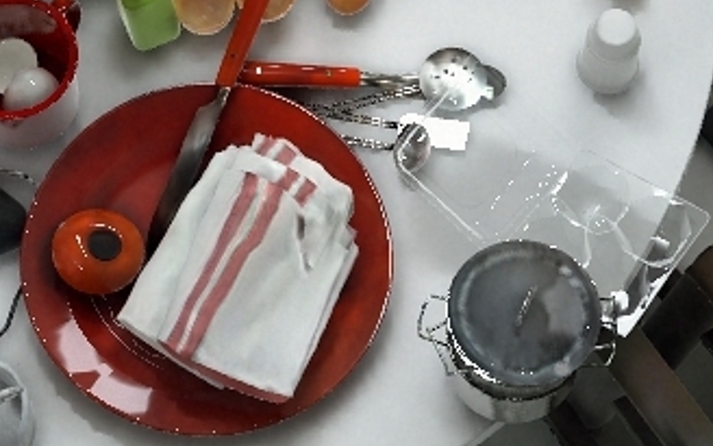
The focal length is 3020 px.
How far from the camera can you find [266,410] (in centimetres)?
206.3

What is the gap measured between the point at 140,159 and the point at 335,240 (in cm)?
16.7

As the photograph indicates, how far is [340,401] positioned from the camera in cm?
208.7

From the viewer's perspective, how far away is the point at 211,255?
204.3 cm

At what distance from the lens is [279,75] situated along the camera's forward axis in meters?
2.14

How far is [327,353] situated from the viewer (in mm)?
2080

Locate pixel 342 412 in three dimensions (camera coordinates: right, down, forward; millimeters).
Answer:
(-10, 130, 2085)

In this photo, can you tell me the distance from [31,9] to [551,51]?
1.224ft

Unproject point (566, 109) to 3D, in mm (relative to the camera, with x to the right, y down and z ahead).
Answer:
(150, -81, 2158)

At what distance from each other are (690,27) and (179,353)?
0.45 metres

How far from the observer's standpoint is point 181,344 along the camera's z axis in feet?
6.65

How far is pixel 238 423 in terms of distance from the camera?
2058 millimetres

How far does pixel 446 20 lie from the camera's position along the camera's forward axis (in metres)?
2.18

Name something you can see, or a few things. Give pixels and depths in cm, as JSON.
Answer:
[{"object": "white striped towel", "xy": [224, 303], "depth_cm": 202.7}, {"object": "clear plastic egg carton", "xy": [496, 122], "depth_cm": 212.7}]

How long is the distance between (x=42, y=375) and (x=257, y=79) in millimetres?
258
